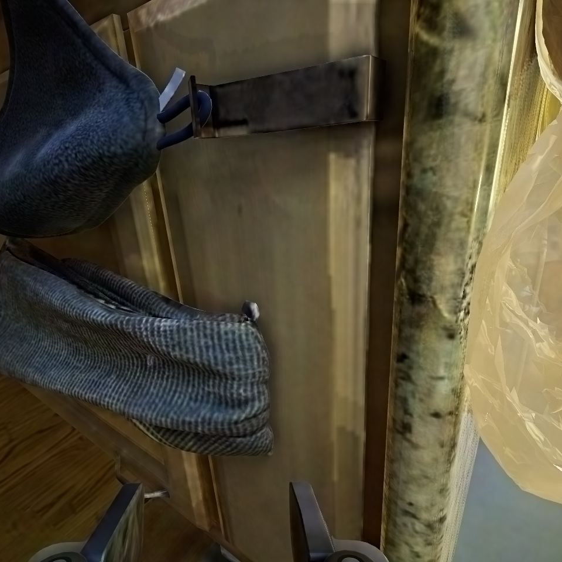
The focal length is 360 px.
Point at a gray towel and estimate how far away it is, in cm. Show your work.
Location: (111, 342)
Endpoints: (112, 412), (154, 290)
Size in pixels = sqrt((154 - 112)^2 + (412 - 290)^2) = 129 px
Physical size ≈ 9.1 cm
Depth = focal length * physical size / size in pixels = 360 * 9.1 / 129 = 25.4 cm
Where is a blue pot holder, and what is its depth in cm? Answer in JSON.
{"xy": [47, 181], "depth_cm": 23.0}
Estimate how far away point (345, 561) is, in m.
0.075
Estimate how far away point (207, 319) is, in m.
0.223
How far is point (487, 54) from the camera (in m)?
0.107
